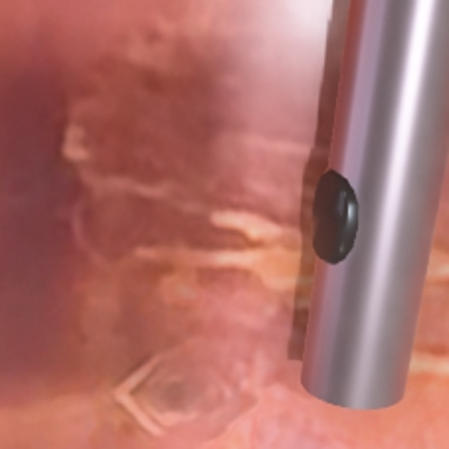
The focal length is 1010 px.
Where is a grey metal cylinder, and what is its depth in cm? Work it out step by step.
Position in the image: (402, 72)
Edge pixels: (320, 177), (441, 199)
Span in the image = √((441 - 320)² + (199 - 177)²) = 123 px
Real span ≈ 2.4 cm
Depth = focal length · real span / span in the image = 1010 · 2.4 / 123 = 19.7 cm
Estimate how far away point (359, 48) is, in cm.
18.5
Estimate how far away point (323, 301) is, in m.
0.207
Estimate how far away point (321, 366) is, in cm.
21.2
